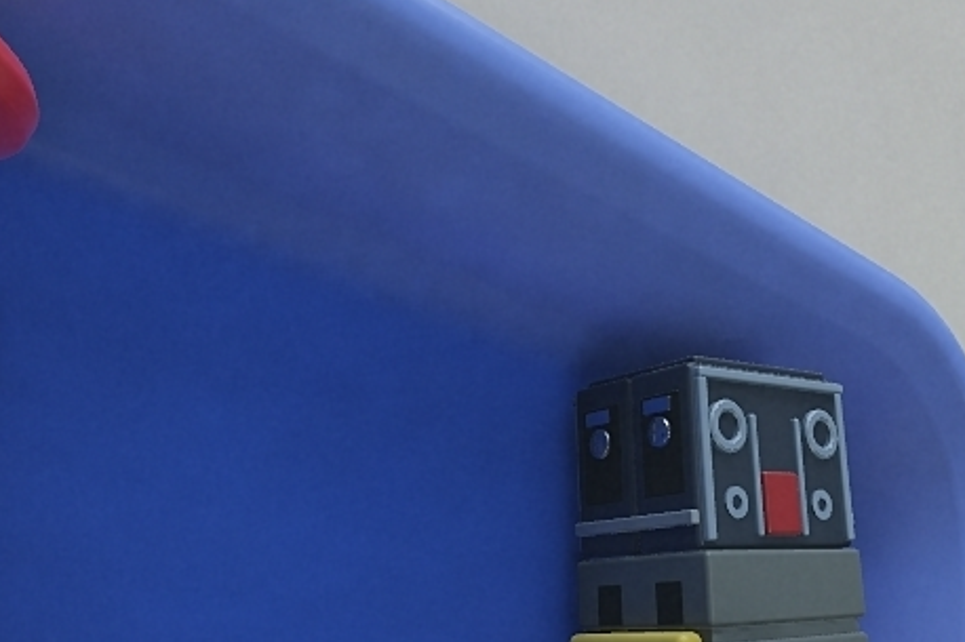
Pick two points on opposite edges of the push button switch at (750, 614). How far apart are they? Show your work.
Actual size ≈ 4.1 cm
Endpoints: (577, 614), (865, 614)
Apparent size = 865 − 577 = 288 px
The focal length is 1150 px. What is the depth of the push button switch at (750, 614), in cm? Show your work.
Depth = focal length × actual size ÷ apparent size = 1150 × 4.1 ÷ 288 = 16.4 cm
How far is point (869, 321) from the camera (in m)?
0.184
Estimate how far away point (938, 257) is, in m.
0.270
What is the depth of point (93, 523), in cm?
12.1
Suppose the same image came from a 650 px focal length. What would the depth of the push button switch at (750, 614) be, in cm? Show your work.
Depth = focal length × actual size ÷ apparent size = 650 × 4.1 ÷ 288 = 9.3 cm
